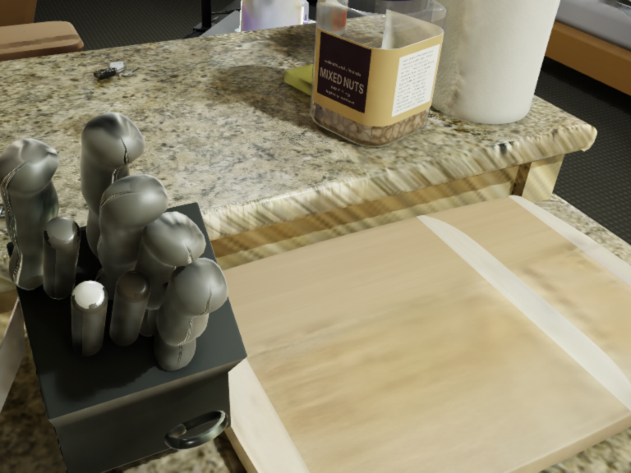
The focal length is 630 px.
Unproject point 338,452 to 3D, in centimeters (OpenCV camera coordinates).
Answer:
(1.8, 17.3, 51.1)

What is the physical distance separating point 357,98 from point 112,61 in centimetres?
41.3

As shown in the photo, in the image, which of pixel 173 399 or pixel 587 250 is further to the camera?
pixel 587 250

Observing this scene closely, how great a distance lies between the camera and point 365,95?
699 mm

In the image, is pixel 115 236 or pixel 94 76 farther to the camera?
pixel 94 76

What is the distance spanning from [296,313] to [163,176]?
0.654 feet

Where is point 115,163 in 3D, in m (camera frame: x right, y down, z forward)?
(-0.093, -0.034, 0.292)

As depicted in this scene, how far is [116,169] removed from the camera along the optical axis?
1.010 feet

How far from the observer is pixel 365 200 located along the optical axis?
0.70 meters

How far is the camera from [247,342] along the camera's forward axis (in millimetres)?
603

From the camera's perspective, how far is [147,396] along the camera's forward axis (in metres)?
0.43

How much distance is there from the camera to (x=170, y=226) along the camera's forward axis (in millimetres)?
297

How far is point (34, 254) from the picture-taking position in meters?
0.36

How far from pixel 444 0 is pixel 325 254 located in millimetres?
337

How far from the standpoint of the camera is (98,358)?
1.276 ft

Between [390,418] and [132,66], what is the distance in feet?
2.06
